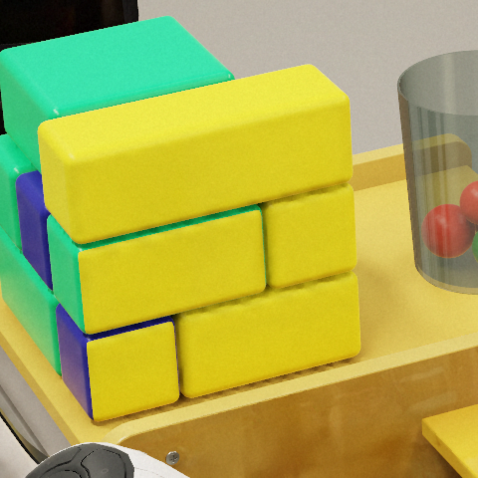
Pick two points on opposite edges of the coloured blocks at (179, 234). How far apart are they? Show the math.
Real size ≈ 23.2 cm
Endpoints: (155, 17), (197, 396)
Apparent size = sqrt((197 - 155)^2 + (396 - 17)^2) = 381 px
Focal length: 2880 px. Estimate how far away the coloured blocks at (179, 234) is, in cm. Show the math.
Depth = focal length * real size / apparent size = 2880 * 23.2 / 381 = 175.4 cm
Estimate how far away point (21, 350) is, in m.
1.734
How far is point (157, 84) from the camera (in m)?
1.651
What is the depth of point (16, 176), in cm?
169.4
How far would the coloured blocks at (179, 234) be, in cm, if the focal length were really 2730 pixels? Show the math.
Depth = focal length * real size / apparent size = 2730 * 23.2 / 381 = 166.2 cm
